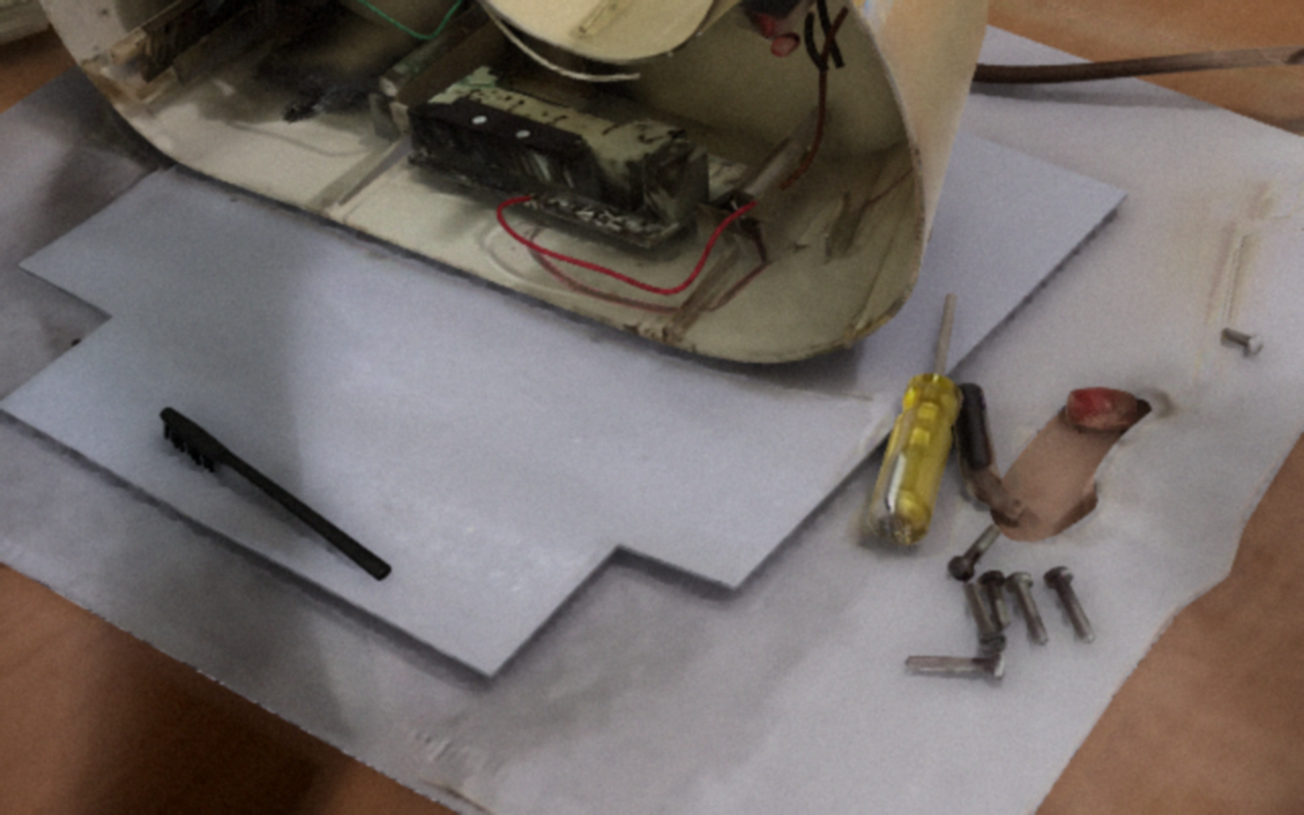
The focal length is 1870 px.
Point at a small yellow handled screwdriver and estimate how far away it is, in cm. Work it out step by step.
Location: (909, 455)
Edges: (902, 413), (951, 426)
Size in the image = √((951 − 902)² + (426 − 413)²) = 51 px
Real size ≈ 1.3 cm
Distance from the camera = focal length × real size / size in the image = 1870 × 1.3 / 51 = 47.7 cm
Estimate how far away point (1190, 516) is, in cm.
47.6
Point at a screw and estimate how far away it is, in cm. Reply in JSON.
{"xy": [1036, 626], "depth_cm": 44.6}
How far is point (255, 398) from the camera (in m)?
0.513
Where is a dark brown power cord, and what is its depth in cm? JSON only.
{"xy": [1113, 70], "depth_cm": 60.1}
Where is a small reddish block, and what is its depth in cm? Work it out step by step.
Location: (1105, 402)
Edges: (1066, 408), (1136, 408)
Size in the image = 1136 − 1066 = 70 px
Real size ≈ 1.8 cm
Distance from the camera = focal length × real size / size in the image = 1870 × 1.8 / 70 = 48.1 cm
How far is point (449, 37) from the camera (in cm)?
59.4
